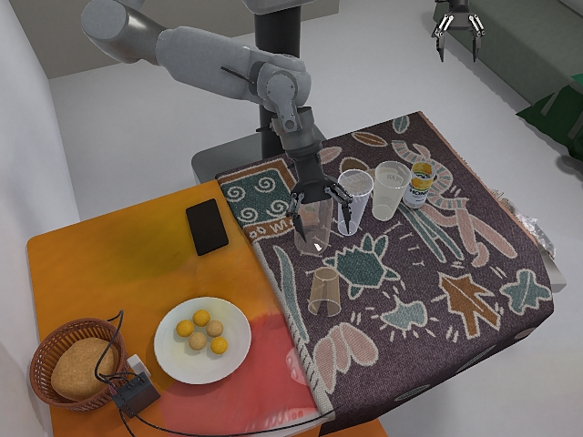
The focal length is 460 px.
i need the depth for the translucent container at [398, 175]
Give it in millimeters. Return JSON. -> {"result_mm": 1118}
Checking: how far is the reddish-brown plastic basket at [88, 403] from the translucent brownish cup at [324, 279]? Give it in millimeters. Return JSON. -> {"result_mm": 513}
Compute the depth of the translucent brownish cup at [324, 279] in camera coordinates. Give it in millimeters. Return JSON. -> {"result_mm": 1007}
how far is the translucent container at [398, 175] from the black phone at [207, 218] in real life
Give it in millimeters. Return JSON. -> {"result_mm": 490}
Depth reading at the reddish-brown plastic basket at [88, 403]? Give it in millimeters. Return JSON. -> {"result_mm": 859}
